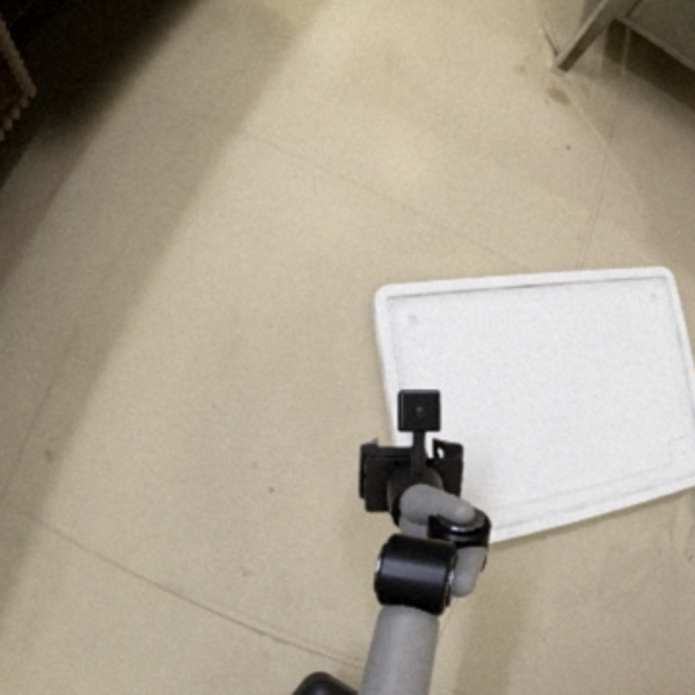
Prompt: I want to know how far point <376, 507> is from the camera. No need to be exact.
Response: 59 centimetres

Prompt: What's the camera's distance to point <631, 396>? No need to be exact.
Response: 82 centimetres

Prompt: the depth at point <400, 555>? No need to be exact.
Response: 44 centimetres

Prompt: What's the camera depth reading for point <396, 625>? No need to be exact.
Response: 42 centimetres

